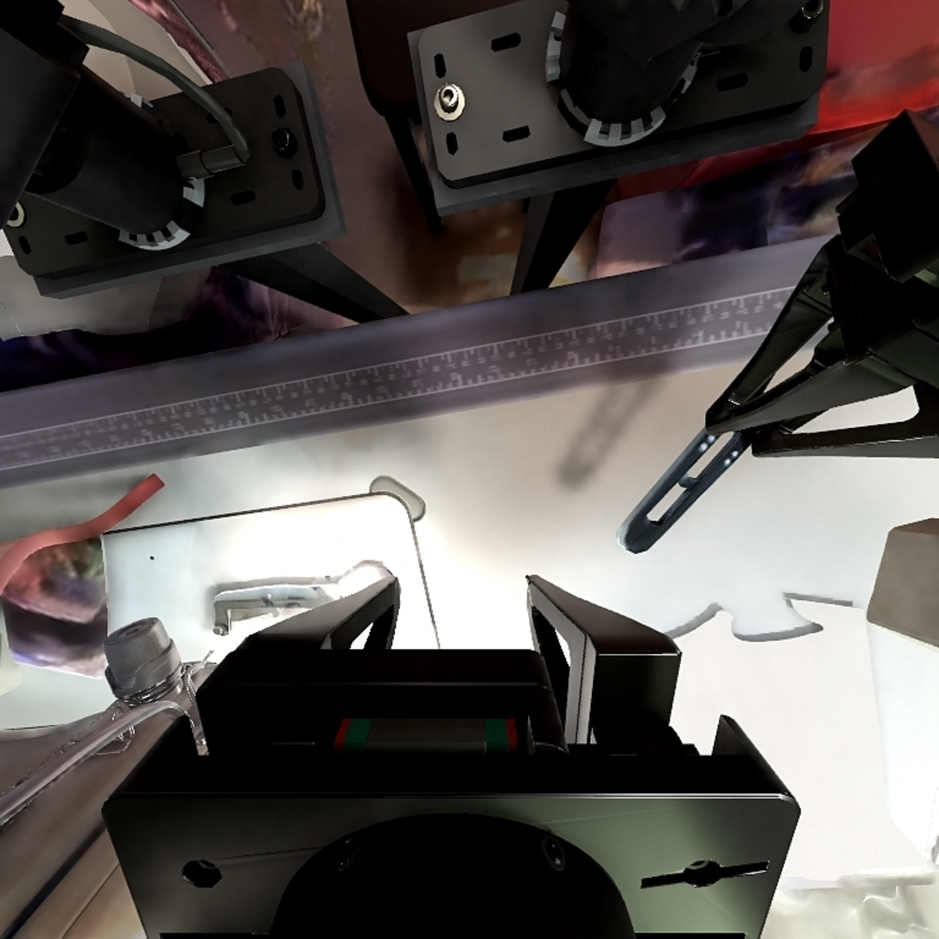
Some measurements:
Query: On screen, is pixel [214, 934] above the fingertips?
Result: no
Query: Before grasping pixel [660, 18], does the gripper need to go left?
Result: no
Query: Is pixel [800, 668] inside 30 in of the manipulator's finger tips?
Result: yes
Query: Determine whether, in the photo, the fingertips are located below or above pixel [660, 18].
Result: below
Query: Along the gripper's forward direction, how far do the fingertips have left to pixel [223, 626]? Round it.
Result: approx. 0.11 m
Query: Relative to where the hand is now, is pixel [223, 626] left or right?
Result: left
